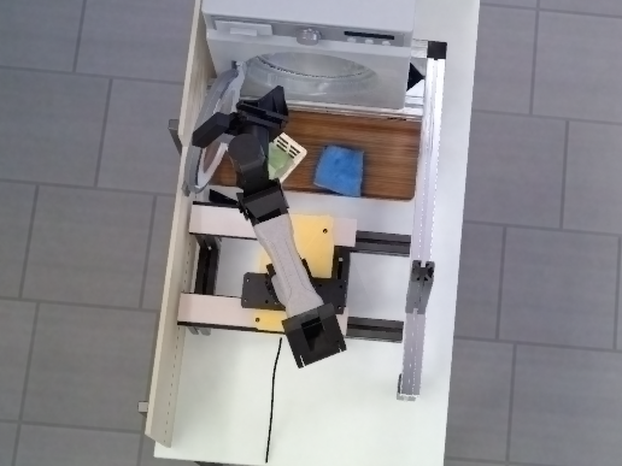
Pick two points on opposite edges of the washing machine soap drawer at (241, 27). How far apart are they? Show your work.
Physical size ~ 10.2 cm
Edge pixels: (215, 25), (272, 31)
Apparent size = sqrt((272 - 215)**2 + (31 - 25)**2) = 57 px
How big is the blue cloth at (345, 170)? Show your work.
Physical size ~ 9.5 cm
Edge pixels: (317, 166), (362, 174)
Apparent size = sqrt((362 - 317)**2 + (174 - 166)**2) = 46 px
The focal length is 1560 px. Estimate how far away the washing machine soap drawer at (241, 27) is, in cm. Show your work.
Depth = focal length * physical size / apparent size = 1560 * 10.2 / 57 = 279.2 cm
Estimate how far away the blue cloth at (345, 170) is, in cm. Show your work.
Depth = focal length * physical size / apparent size = 1560 * 9.5 / 46 = 322.2 cm
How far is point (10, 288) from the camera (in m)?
3.983
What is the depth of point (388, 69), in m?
2.971
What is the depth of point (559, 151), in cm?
417.3
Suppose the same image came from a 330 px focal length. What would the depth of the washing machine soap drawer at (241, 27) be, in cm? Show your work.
Depth = focal length * physical size / apparent size = 330 * 10.2 / 57 = 59.1 cm
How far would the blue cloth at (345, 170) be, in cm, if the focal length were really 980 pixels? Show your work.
Depth = focal length * physical size / apparent size = 980 * 9.5 / 46 = 202.4 cm
